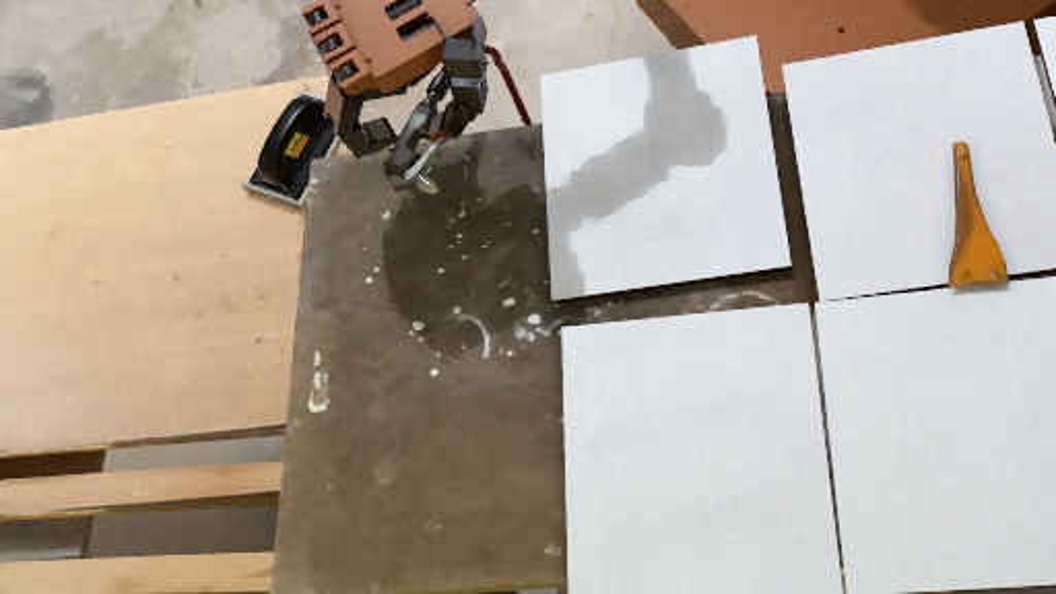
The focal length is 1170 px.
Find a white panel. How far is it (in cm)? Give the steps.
Location: (691, 213)
Endpoints: (547, 187), (774, 152)
Span in the image = sqrt((774 - 547)^2 + (187 - 152)^2) = 230 px
Physical span ≈ 25.2 cm
Depth = focal length * physical span / span in the image = 1170 * 25.2 / 230 = 128.2 cm
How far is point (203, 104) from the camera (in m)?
1.839
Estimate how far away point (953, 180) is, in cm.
119.1
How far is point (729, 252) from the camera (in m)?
1.223
